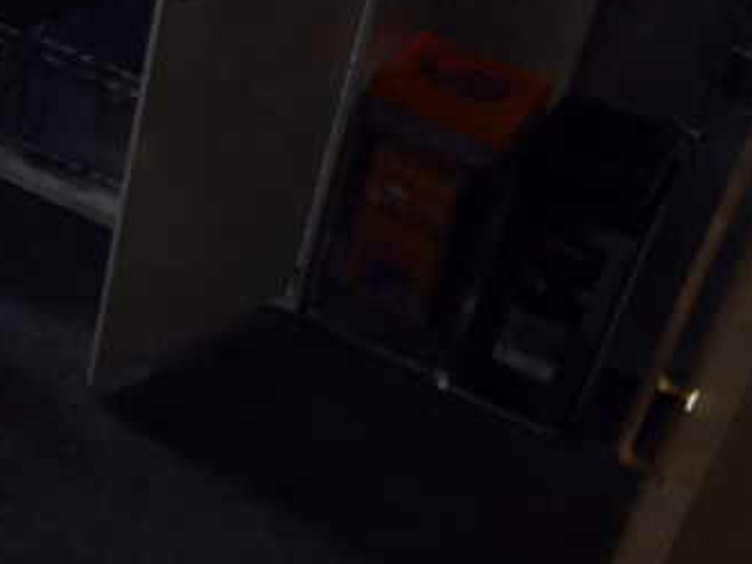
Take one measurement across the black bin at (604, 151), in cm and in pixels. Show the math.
Real span ≈ 26.8 cm
Edges: (539, 126), (663, 174)
Span in pixels = √((663 − 539)² + (174 − 126)²) = 133 px
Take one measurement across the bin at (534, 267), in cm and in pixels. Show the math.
Real span ≈ 30.0 cm
Edges: (494, 251), (627, 301)
Span in pixels = √((627 − 494)² + (301 − 251)²) = 142 px
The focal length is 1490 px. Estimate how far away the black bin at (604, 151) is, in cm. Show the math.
Depth = focal length × real span / span in pixels = 1490 × 26.8 / 133 = 300.2 cm
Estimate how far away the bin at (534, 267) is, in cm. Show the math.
Depth = focal length × real span / span in pixels = 1490 × 30.0 / 142 = 314.8 cm
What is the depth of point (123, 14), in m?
4.12
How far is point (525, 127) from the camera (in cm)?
321.3
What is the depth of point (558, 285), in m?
3.19
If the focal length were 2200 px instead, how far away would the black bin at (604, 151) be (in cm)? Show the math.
Depth = focal length × real span / span in pixels = 2200 × 26.8 / 133 = 443.3 cm
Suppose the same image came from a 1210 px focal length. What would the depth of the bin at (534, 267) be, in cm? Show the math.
Depth = focal length × real span / span in pixels = 1210 × 30.0 / 142 = 255.6 cm
